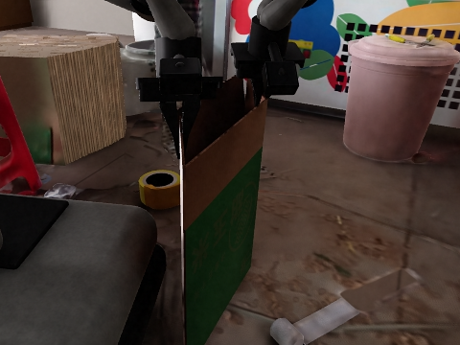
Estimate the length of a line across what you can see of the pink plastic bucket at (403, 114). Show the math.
True size ≈ 28.6 cm
Edge pixels: (373, 159), (398, 65)
Apparent size = √((398 - 373)² + (159 - 65)²) = 97 px
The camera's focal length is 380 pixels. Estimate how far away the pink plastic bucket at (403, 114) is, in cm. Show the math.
Depth = focal length · true size / apparent size = 380 · 28.6 / 97 = 112.0 cm
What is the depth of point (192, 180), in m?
0.400
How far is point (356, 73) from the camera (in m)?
1.119
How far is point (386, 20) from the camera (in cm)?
121.1
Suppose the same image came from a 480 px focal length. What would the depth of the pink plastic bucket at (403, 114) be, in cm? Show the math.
Depth = focal length · true size / apparent size = 480 · 28.6 / 97 = 141.5 cm
